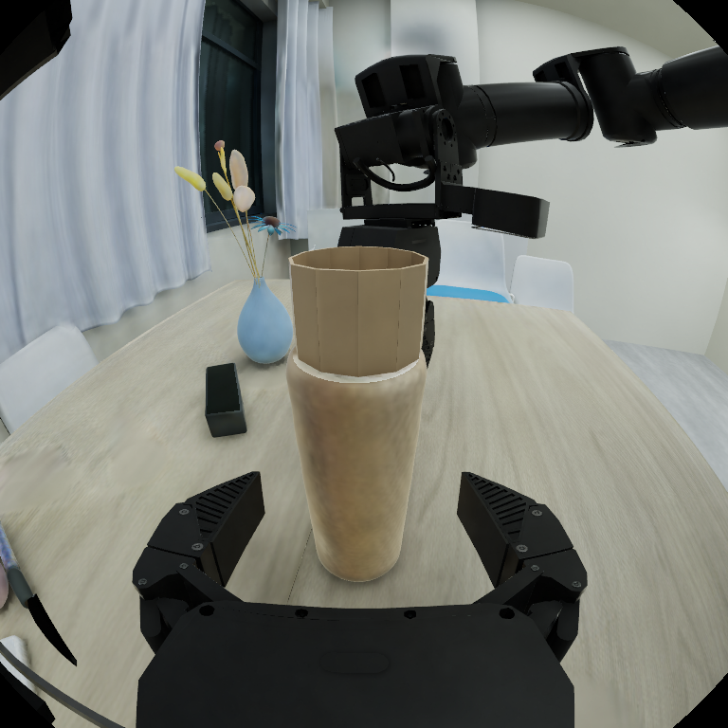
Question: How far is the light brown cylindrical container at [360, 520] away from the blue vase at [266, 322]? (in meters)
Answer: Approx. 0.337 m.

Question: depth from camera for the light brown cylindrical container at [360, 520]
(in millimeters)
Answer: Approx. 159 mm.

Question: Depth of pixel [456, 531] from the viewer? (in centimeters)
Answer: Approx. 23.8 cm.

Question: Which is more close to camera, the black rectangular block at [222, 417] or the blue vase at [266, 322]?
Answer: The black rectangular block.

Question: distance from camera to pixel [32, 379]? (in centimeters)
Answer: Approx. 53.2 cm.

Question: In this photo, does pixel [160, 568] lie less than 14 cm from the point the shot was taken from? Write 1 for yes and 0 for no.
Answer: 1

